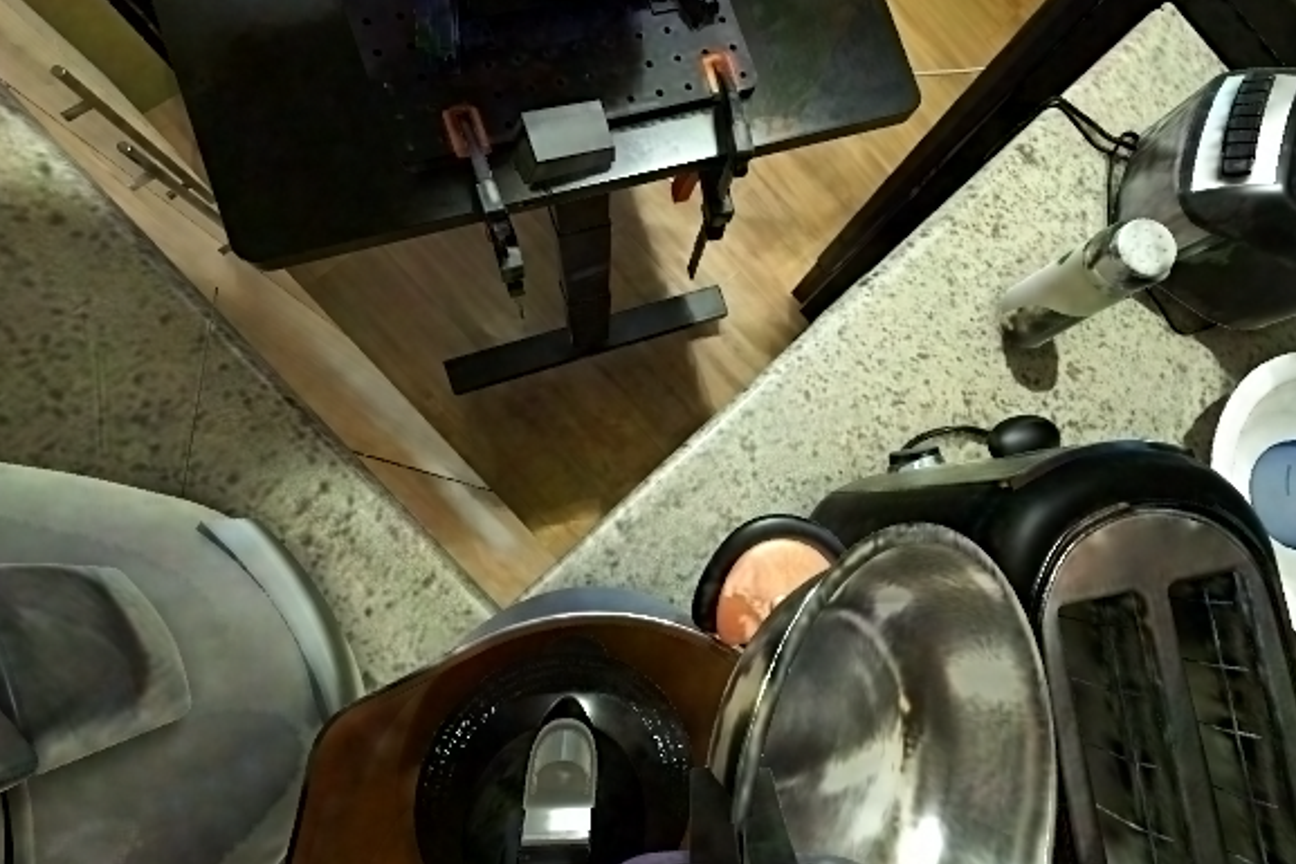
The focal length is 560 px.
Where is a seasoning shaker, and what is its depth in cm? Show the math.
Pixel: (1068, 299)
Edges: (1062, 255), (1093, 315)
Apparent size = √((1093 − 1062)² + (315 − 255)²) = 68 px
Actual size ≈ 4.7 cm
Depth = focal length × actual size ÷ apparent size = 560 × 4.7 ÷ 68 = 38.7 cm
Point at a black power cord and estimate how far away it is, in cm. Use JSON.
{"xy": [1038, 111], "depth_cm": 49.1}
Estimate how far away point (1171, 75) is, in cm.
50.9
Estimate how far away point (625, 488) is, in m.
1.282
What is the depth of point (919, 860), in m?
0.151
